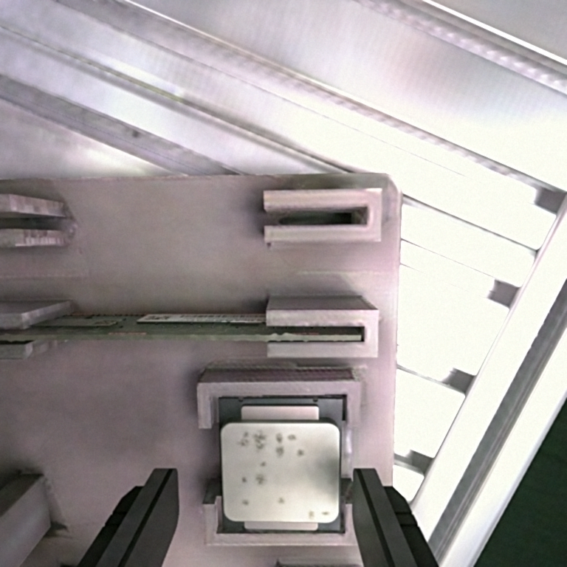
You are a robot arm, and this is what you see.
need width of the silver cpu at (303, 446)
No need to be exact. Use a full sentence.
The span of the silver cpu at (303, 446) from edge to edge is 4 cm.
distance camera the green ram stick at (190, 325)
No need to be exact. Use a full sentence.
Relative to the camera, the green ram stick at (190, 325) sits at a depth of 11 cm.
